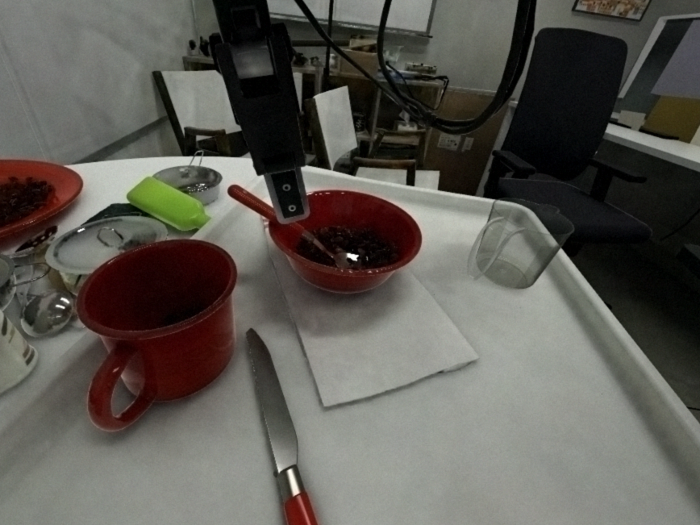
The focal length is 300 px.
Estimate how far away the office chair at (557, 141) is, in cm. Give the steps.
Real span ≈ 92.4 cm
Edge pixels: (541, 29), (575, 256)
Apparent span = √((575 - 541)² + (256 - 29)²) = 230 px
Distance from the camera = focal length × real span / apparent span = 300 × 92.4 / 230 = 120.5 cm
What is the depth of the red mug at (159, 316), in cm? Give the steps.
Real span ≈ 11.2 cm
Edge pixels: (151, 242), (169, 401)
Apparent span = √((169 - 151)² + (401 - 242)²) = 160 px
Distance from the camera = focal length × real span / apparent span = 300 × 11.2 / 160 = 21.0 cm
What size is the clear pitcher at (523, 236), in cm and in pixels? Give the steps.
Real span ≈ 11.2 cm
Edge pixels: (500, 286), (539, 204)
Apparent span = √((539 - 500)² + (286 - 204)²) = 91 px
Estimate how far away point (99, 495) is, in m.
0.164
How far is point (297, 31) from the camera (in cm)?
178.4
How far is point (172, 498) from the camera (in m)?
0.166
